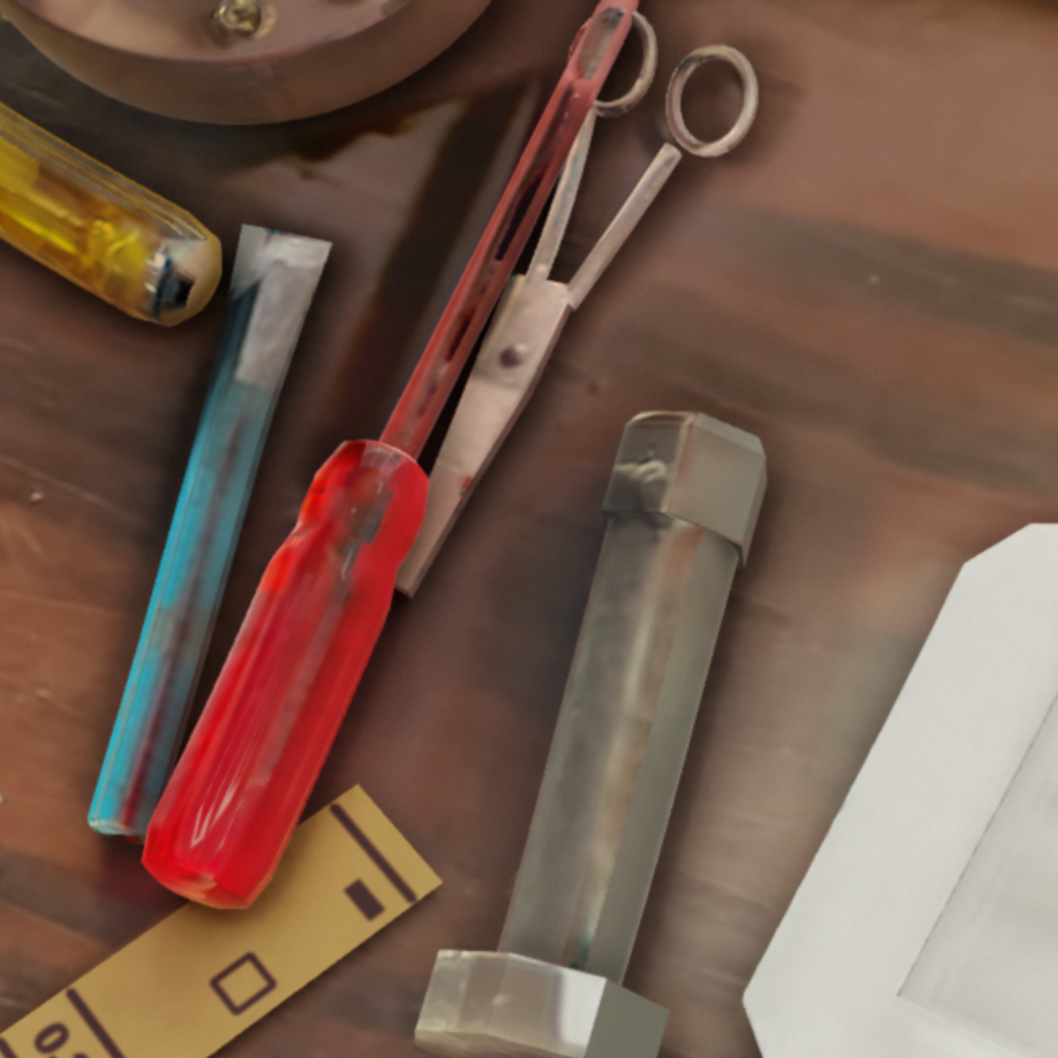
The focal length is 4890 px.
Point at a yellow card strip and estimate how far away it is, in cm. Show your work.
Pixel: (75, 1037)
Edge pixels: (175, 910), (254, 1022)
Size in pixels = √((254 − 175)² + (1022 − 910)²) = 137 px
Real size ≈ 3.1 cm
Depth = focal length × real size ÷ size in pixels = 4890 × 3.1 ÷ 137 = 110.6 cm
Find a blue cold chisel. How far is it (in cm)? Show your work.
Pixel: (226, 447)
Edge pixels: (128, 842), (287, 233)
Size in pixels = √((287 − 128)² + (842 − 233)²) = 629 px
Real size ≈ 14.3 cm
Depth = focal length × real size ÷ size in pixels = 4890 × 14.3 ÷ 629 = 111.2 cm
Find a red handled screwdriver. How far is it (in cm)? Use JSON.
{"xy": [196, 851], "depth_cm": 103.6}
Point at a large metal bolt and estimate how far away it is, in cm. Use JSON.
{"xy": [584, 825], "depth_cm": 102.0}
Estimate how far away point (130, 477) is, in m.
1.09
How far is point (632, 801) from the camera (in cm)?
102.3
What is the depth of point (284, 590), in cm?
105.1
